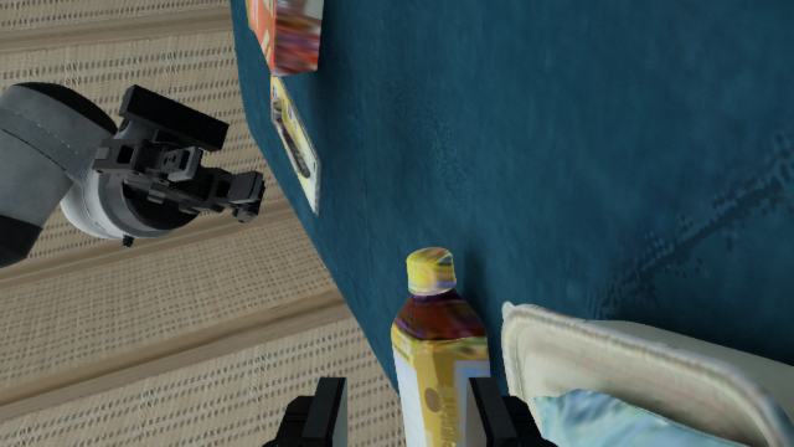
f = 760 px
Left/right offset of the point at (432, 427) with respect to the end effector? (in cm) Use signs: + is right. +2.3
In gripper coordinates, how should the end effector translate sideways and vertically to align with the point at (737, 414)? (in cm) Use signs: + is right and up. (+10.9, -2.3)
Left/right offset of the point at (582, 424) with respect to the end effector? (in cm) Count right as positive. +6.9
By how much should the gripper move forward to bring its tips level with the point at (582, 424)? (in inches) 3.8
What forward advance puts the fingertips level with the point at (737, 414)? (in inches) 2.1
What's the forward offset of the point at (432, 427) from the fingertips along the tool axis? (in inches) 12.9
